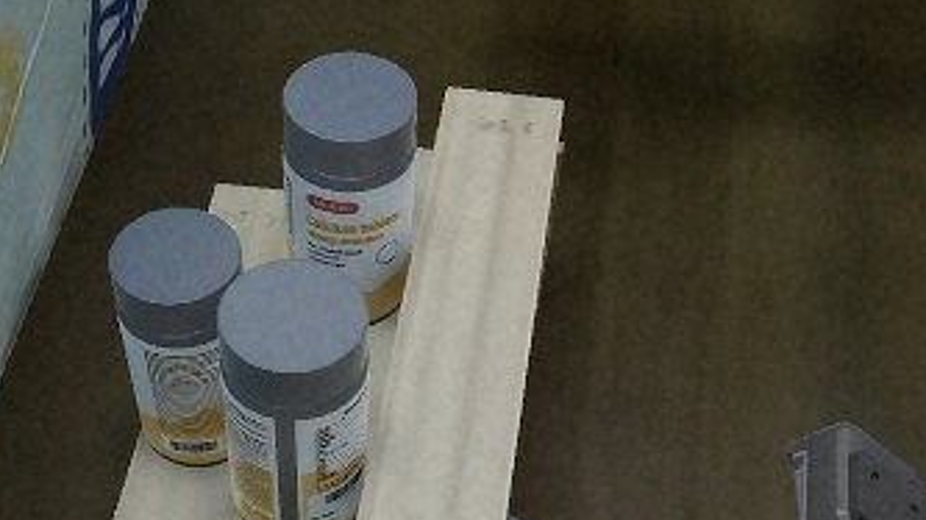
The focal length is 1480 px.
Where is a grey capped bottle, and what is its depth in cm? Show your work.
Position in the image: (268, 443)
Endpoints: (228, 454), (366, 446)
Span in the image = √((366 - 228)² + (454 - 446)²) = 138 px
True span ≈ 5.1 cm
Depth = focal length × true span / span in the image = 1480 × 5.1 / 138 = 54.7 cm
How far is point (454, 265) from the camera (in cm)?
60.7
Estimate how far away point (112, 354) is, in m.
0.74
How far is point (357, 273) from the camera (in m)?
0.61
